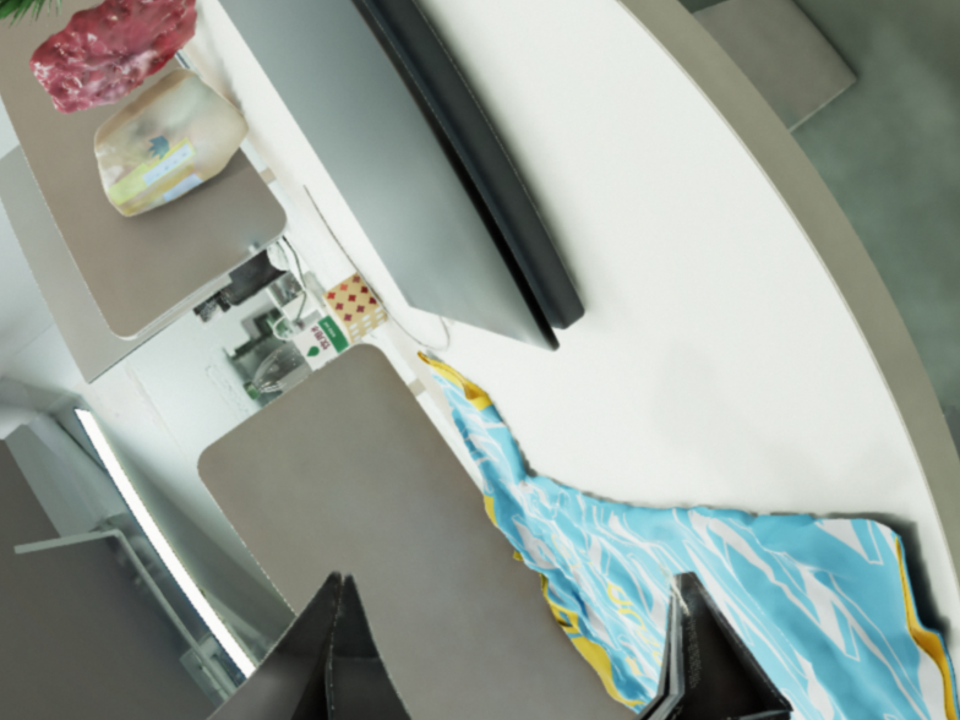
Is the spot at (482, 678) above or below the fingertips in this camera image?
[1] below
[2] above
1
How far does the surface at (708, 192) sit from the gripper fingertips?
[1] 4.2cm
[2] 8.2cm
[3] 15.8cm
3
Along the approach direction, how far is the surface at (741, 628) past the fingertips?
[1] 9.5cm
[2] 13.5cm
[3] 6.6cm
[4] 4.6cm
2
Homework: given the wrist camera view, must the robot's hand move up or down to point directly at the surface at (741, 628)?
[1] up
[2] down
2
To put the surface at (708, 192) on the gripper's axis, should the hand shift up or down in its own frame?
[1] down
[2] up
2
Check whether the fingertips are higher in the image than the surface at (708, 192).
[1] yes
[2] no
2
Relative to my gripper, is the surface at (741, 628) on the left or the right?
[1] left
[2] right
2
